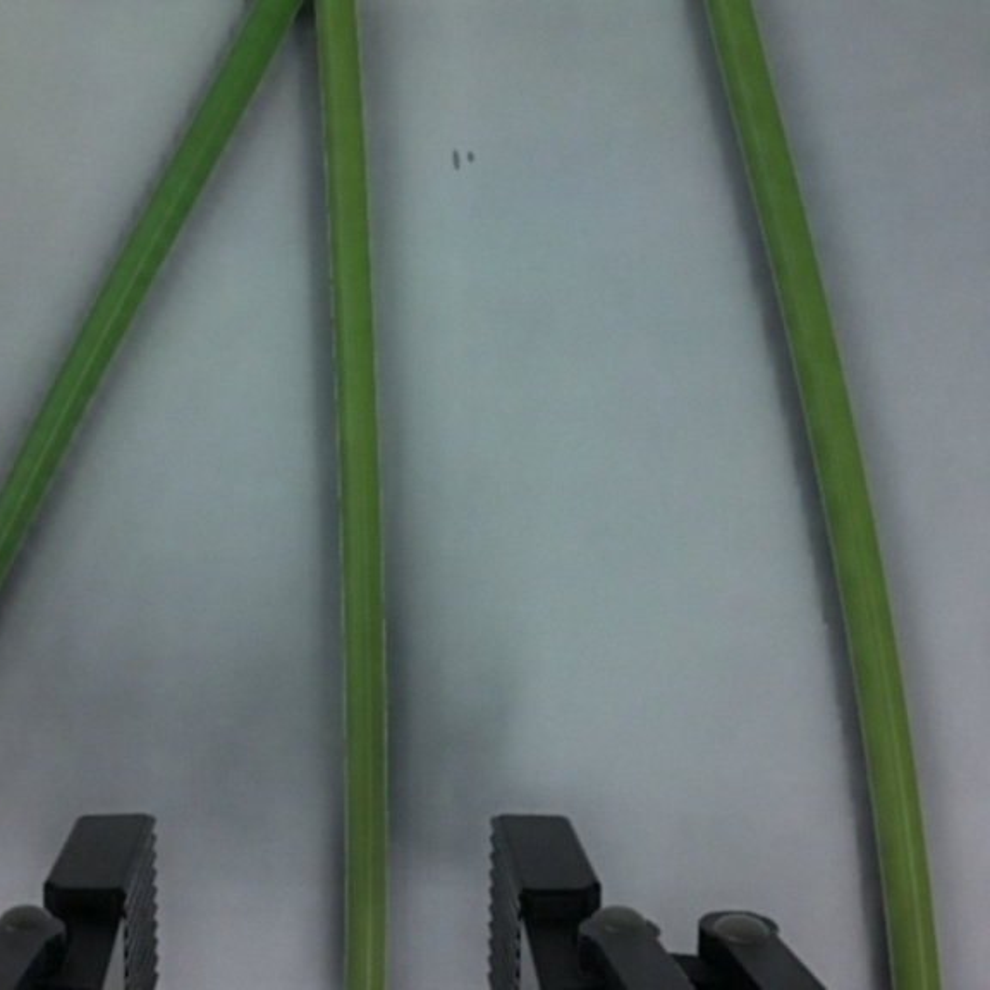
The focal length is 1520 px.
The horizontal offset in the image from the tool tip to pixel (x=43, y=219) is 3.5 centimetres to the left.
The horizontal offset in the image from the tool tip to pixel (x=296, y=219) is 0.4 centimetres to the left.
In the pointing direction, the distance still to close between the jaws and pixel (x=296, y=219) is 4.2 centimetres.
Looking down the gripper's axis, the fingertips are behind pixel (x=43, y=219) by 4.3 centimetres.
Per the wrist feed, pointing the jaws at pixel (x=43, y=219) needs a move up.
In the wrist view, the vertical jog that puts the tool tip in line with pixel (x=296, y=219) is 7.1 centimetres up.
